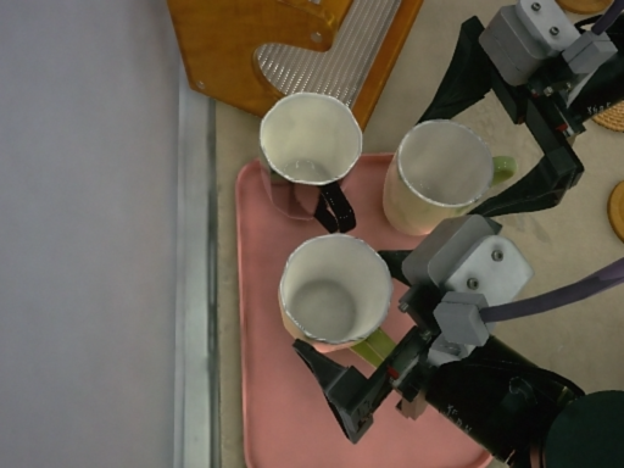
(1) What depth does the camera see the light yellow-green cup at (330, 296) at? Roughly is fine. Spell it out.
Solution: Forty-eight centimetres.
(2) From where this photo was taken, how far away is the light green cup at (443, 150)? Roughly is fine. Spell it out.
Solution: Forty-eight centimetres.
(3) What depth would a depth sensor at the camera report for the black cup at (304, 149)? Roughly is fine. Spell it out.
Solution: Fifty centimetres.
